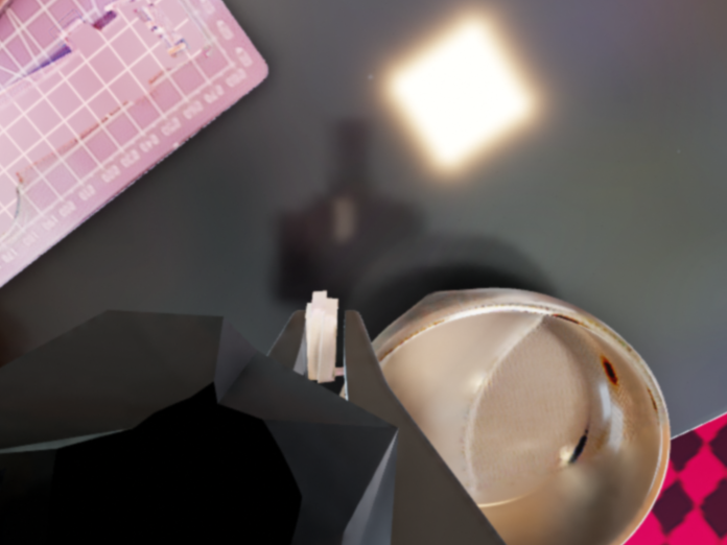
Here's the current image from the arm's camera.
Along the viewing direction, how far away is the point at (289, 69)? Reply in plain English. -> Roughly 19.4 cm.
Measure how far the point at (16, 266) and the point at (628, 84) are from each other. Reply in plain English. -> Approximately 23.3 cm.
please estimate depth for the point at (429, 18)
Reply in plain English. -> About 19.0 cm from the camera.
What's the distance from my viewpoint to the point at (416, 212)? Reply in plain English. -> The camera is 20.8 cm from the point at (416, 212).
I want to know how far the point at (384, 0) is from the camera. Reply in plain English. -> It's roughly 18.8 cm from the lens.
